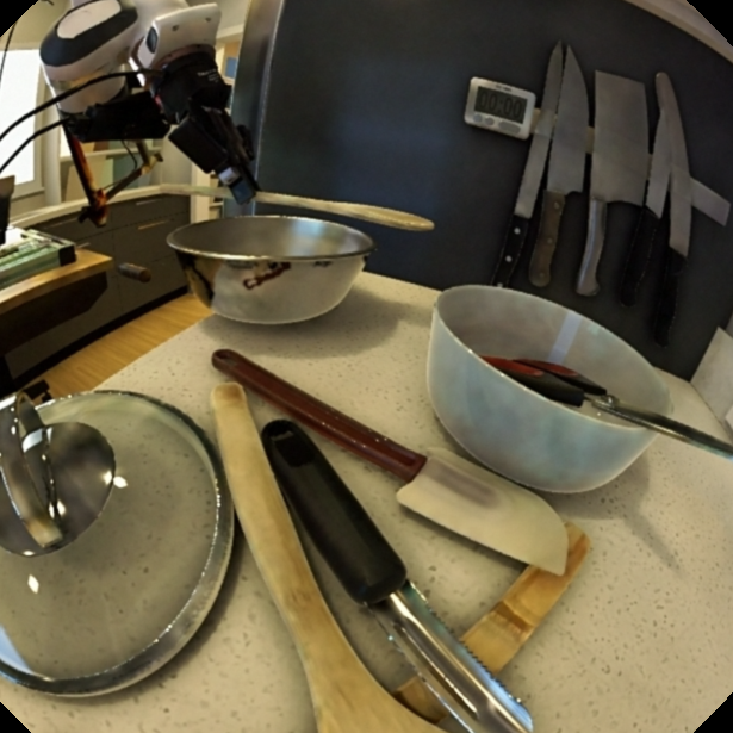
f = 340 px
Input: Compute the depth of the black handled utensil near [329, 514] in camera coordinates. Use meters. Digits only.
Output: 0.123
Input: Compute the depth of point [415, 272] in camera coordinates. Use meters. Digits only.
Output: 0.448
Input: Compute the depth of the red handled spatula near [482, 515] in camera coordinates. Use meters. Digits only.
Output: 0.142
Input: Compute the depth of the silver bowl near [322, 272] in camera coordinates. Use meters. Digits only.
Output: 0.242
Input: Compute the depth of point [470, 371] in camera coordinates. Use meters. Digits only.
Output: 0.159
